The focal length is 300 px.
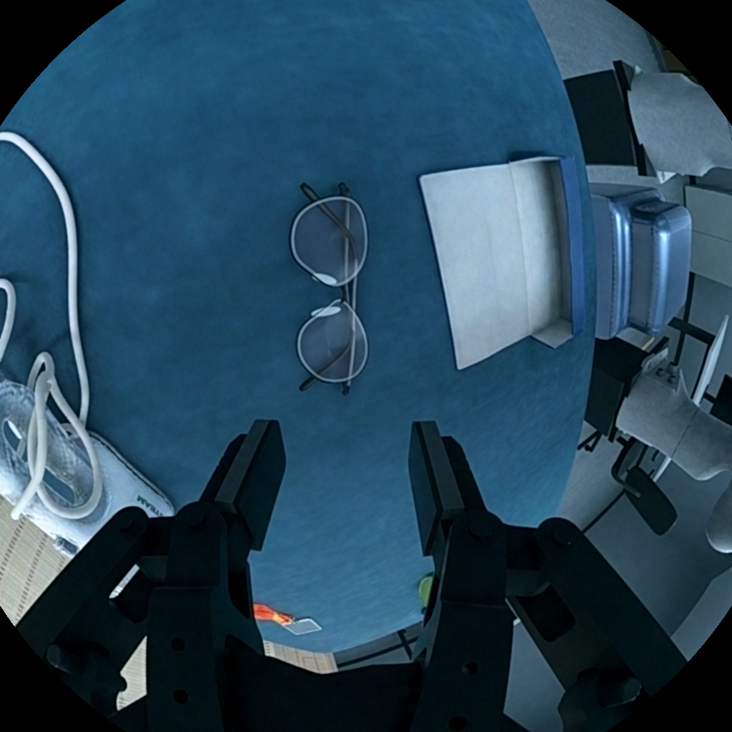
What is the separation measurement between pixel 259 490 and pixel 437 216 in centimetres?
18.8

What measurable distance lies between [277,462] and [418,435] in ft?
0.150

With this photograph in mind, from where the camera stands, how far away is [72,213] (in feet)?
0.337

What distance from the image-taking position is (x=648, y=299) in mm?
328

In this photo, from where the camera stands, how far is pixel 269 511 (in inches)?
3.16

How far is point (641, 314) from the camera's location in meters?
0.352

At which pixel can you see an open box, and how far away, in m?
[526,224], 0.205 m

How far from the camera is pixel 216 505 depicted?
0.207 ft

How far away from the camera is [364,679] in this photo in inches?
1.11

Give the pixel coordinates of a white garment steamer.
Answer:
[76, 427]

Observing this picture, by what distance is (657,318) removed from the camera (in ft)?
1.074

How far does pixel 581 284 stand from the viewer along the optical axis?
211 millimetres

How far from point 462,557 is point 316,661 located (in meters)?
1.352

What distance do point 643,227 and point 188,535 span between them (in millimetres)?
564

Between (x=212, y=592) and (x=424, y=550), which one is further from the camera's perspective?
(x=424, y=550)

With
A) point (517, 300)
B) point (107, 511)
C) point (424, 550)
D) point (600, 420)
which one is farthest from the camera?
point (600, 420)

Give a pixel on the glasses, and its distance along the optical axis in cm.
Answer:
[328,327], 18.2 cm

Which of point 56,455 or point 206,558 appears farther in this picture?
point 56,455

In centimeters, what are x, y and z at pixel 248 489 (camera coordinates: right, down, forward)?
(-2.9, 3.0, 6.6)

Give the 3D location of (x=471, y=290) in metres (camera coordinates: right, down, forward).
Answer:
(0.080, -0.057, 0.213)
